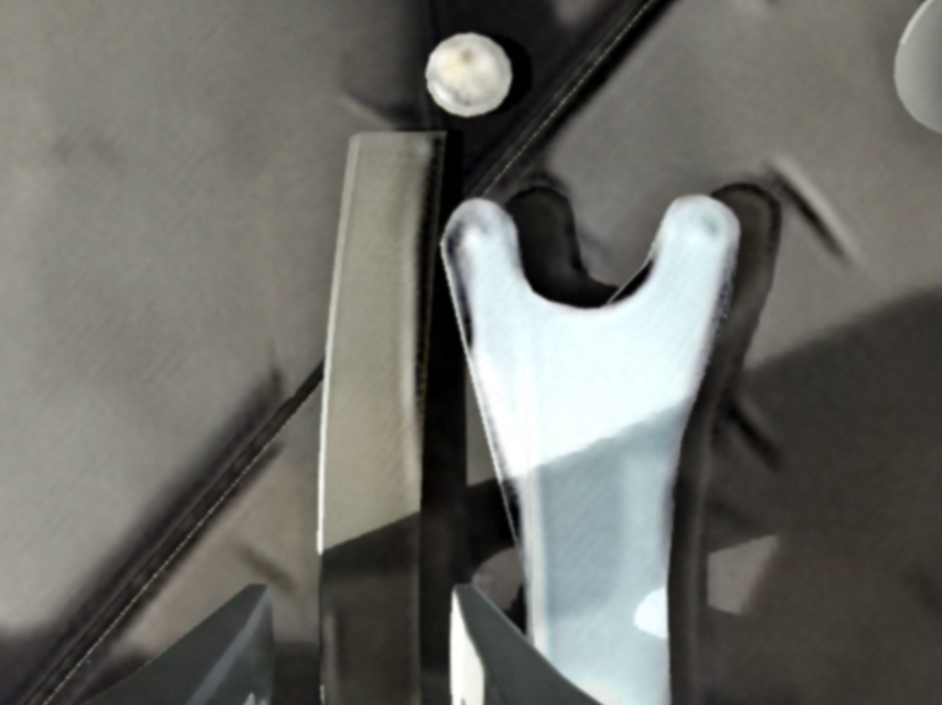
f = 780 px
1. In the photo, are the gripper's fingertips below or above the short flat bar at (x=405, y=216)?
In the photo, the gripper's fingertips are below the short flat bar at (x=405, y=216).
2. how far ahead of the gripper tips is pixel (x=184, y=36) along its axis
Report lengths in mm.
About 47 mm, forward only.
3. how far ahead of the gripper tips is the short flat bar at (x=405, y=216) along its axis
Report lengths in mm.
About 30 mm, forward only.
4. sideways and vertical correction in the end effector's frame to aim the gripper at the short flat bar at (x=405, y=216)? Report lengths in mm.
Shift 6 mm to the right and 51 mm up.
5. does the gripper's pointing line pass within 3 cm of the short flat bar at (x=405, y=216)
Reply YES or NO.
NO
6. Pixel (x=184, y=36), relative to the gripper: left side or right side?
Pixel (x=184, y=36)? left.
